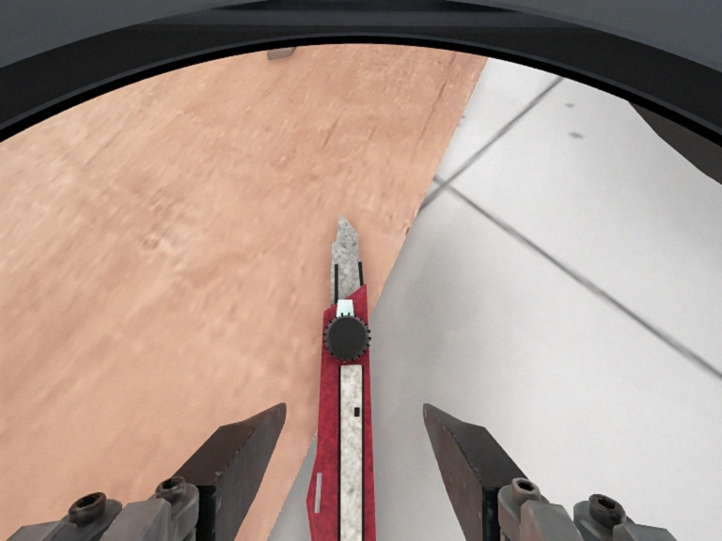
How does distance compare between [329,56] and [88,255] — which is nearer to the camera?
[88,255]

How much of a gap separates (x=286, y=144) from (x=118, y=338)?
0.584 ft

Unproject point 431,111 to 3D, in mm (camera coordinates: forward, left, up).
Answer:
(247, -62, 139)

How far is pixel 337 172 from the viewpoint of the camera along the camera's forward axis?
0.720 ft

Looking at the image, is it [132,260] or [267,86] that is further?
[267,86]

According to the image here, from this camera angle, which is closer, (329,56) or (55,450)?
(55,450)

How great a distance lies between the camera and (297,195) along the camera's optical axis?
211 mm

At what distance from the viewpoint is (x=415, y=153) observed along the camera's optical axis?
227mm

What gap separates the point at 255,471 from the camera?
0.086 m

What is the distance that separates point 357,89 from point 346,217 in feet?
0.457

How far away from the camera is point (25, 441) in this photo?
0.147 metres

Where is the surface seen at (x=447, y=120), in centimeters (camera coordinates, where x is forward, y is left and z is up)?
(24.2, -7.4, 12.8)

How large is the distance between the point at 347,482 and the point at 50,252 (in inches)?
9.49

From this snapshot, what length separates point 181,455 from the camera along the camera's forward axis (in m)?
0.145

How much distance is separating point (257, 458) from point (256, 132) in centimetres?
23.6

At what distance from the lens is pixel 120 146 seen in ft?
0.760

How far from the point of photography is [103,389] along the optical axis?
0.517 ft
